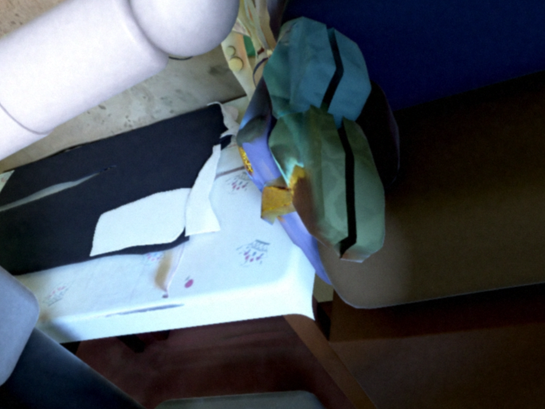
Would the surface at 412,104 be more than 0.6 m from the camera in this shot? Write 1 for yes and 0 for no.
1
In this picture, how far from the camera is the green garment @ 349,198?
around 0.652 m
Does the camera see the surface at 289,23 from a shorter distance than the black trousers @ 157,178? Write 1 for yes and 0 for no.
1
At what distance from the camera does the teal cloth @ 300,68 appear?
around 0.642 m
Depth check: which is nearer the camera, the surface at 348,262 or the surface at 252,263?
the surface at 348,262
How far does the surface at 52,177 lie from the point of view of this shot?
around 1.321 m
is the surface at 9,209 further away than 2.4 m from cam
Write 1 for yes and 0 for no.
0
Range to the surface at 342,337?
around 0.785 m
